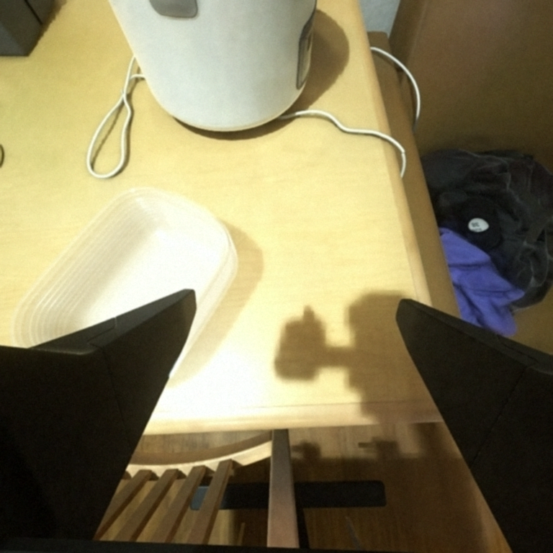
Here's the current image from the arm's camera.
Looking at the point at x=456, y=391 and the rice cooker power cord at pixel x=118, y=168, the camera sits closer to the point at x=456, y=391.
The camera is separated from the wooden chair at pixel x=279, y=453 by 0.401 metres.
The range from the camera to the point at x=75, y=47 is 0.501 metres.
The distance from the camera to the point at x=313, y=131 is 0.426 metres.
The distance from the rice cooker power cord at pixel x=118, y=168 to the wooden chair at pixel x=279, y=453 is 0.508 metres.
